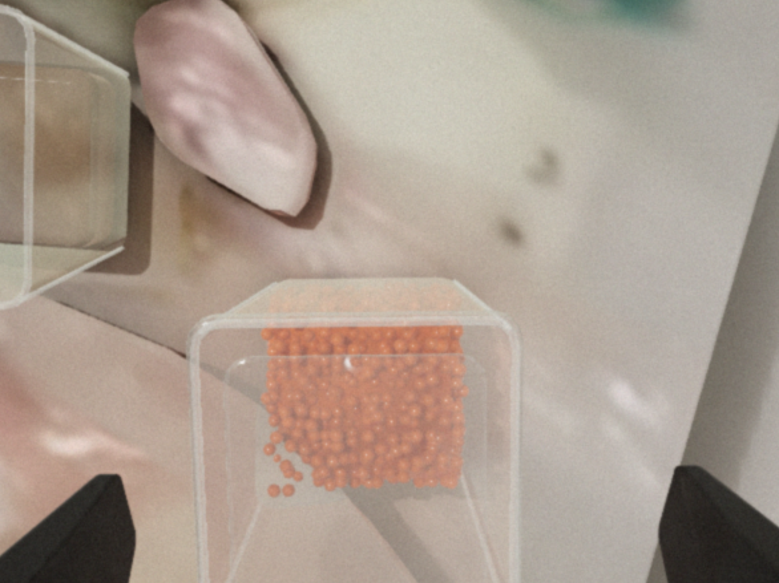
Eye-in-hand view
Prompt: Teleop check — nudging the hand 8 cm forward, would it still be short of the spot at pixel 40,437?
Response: no

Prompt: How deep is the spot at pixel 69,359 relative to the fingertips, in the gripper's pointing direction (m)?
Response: around 0.052 m

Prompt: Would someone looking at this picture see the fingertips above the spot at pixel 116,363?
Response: no

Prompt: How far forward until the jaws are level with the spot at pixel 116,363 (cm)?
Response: around 5.3 cm

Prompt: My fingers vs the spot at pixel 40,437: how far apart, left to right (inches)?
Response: left: 2.9 in

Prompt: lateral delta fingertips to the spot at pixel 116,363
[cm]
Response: left: 5.8 cm

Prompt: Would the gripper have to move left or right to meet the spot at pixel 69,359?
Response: left

